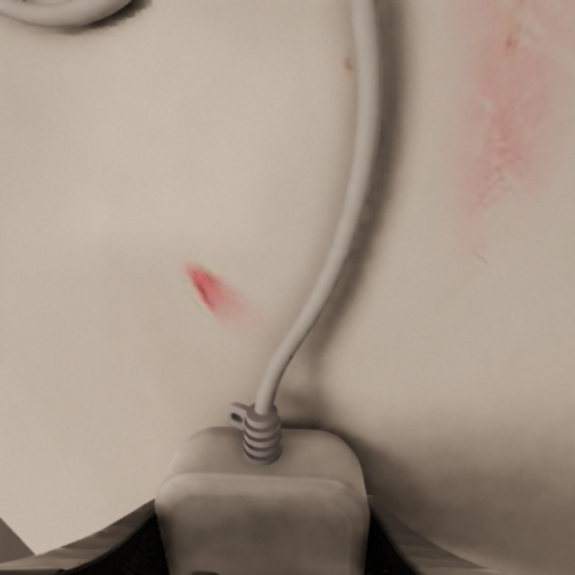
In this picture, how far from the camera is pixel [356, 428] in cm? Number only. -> 12.4
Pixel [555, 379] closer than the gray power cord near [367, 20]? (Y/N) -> N
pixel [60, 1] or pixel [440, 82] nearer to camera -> pixel [440, 82]
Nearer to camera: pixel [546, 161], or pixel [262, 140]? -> pixel [546, 161]
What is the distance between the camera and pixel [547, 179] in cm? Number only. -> 8.3
